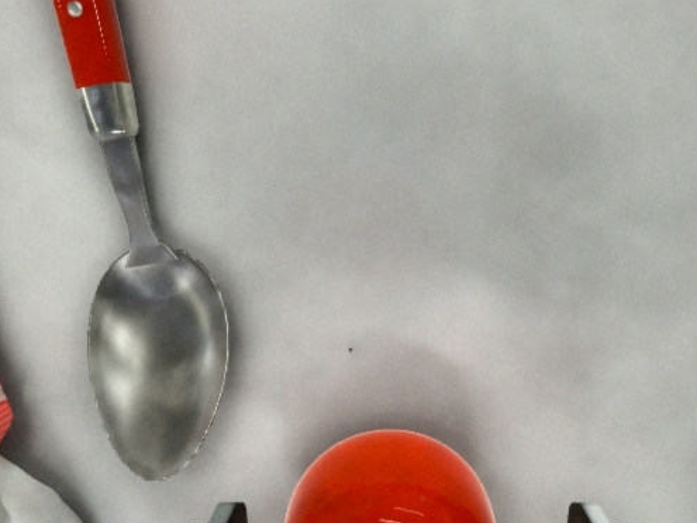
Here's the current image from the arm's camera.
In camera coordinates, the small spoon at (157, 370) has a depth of 17 cm.
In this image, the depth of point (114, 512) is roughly 19 cm.
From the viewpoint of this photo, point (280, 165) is 17 cm away.
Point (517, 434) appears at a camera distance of 18 cm.
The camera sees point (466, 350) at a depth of 18 cm.
